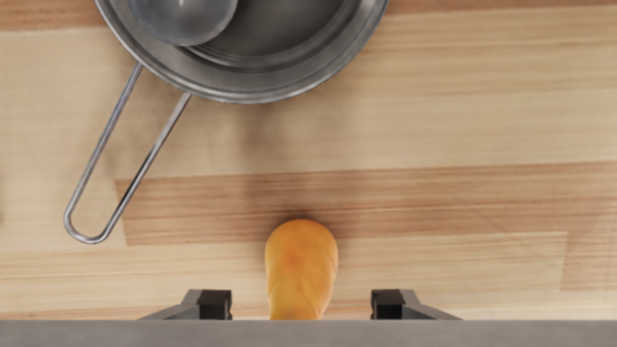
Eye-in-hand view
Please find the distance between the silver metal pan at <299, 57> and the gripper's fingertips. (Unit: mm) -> 91 millimetres
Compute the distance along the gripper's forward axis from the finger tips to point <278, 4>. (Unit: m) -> 0.016 metres
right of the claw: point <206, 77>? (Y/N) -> N
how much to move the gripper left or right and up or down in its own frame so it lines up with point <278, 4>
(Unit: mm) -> Left: 8 millimetres, up: 107 millimetres
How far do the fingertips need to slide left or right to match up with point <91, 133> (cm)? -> Left: 8.2 centimetres
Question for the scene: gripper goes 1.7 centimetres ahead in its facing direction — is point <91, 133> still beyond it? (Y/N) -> Y
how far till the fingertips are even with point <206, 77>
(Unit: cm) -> 0.5 centimetres
